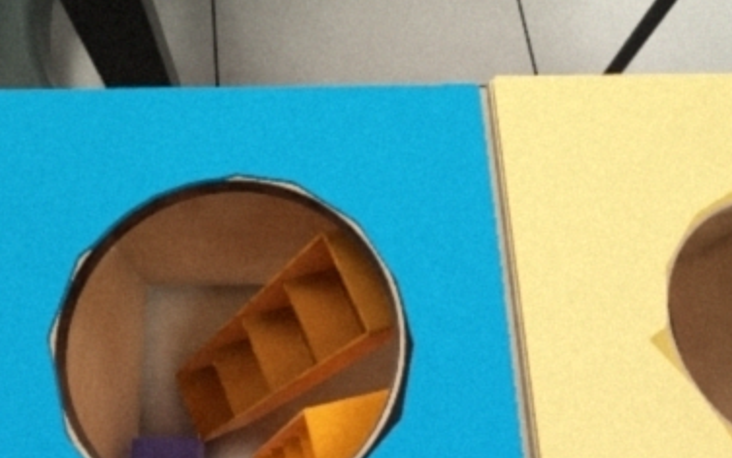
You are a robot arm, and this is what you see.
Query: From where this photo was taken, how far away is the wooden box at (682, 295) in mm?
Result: 292 millimeters
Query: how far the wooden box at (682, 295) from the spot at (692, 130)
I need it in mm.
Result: 151 millimeters
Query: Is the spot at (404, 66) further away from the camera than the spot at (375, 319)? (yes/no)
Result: Yes
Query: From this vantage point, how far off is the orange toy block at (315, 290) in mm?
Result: 194 millimeters
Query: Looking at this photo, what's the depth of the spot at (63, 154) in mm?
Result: 148 millimeters
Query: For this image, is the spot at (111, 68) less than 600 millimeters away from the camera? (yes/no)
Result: No
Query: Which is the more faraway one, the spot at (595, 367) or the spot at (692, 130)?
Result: The spot at (692, 130)
